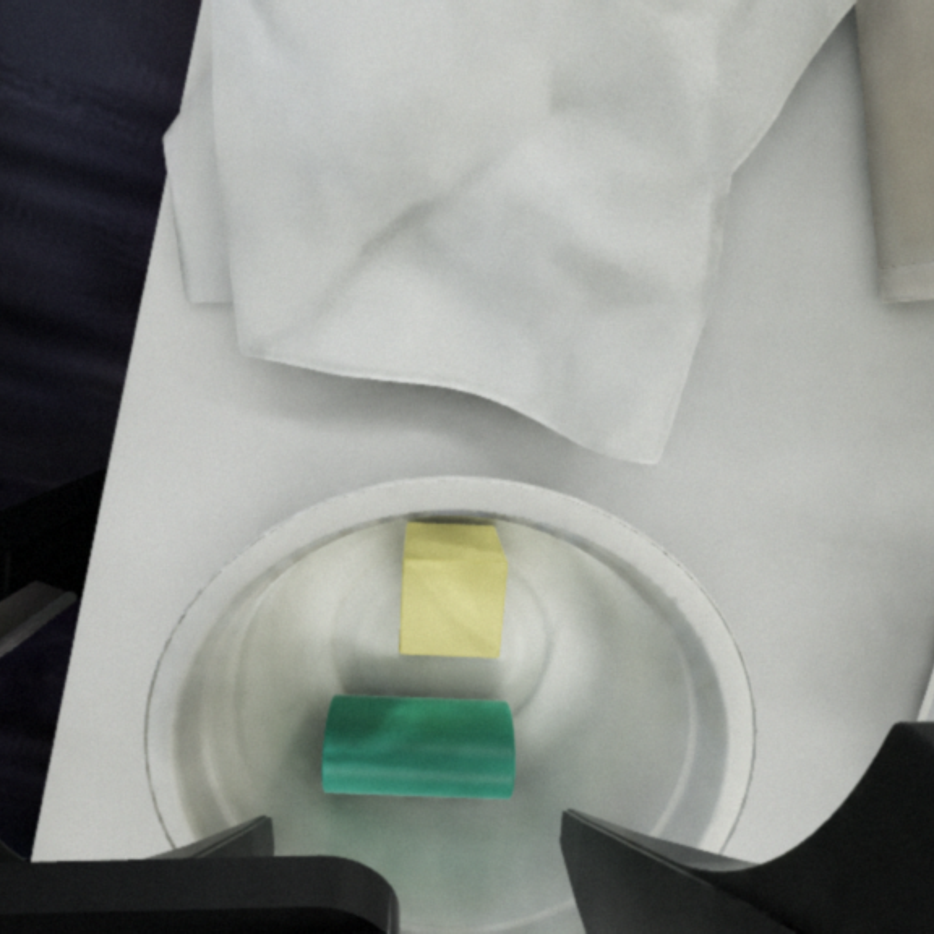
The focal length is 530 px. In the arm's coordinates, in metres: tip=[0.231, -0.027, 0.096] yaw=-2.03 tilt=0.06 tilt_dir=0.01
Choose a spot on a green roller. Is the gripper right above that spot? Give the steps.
Green roller: pixel (372, 743)
Spot straight below the gripper: (419, 742)
Gap right in the image ≈ -0.014 m
Gap up in the image ≈ 0.000 m
Image right, in the arm's axes = (cos(yaw), sin(yaw)) = (cos(-2.03), sin(-2.03)) = (-0.443, -0.896)
Image up, in the arm's axes = (-sin(yaw), cos(yaw)) = (0.896, -0.443)
Move = gap right · image right + gap up · image up = -0.014 · (-0.443, -0.896) + 0.000 · (0.896, -0.443) = (0.006, 0.013) m
Goal = tip + move = (0.231, -0.027) + (0.006, 0.013) = (0.237, -0.014) m
Distance to move = √(0.006² + 0.013²) = 0.014 m
Lined up (within 0.02 m)? 0.014 < 0.02, so yes
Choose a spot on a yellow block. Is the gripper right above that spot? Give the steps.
Yellow block: pixel (456, 623)
Spot straight below the gripper: (419, 742)
Gap right in the image ≈ 0.011 m
Gap up in the image ≈ 0.043 m
Image right, in the arm's axes = (cos(yaw), sin(yaw)) = (cos(-2.03), sin(-2.03)) = (-0.443, -0.896)
Image up, in the arm's axes = (-sin(yaw), cos(yaw)) = (0.896, -0.443)
Move = gap right · image right + gap up · image up = 0.011 · (-0.443, -0.896) + 0.043 · (0.896, -0.443) = (0.034, -0.029) m
Goal = tip + move = (0.231, -0.027) + (0.034, -0.029) = (0.265, -0.056) m
Distance to move = √(0.034² + (-0.029)²) = 0.045 m
Lined up (within 0.02 m)? 0.045 ≥ 0.02, so no
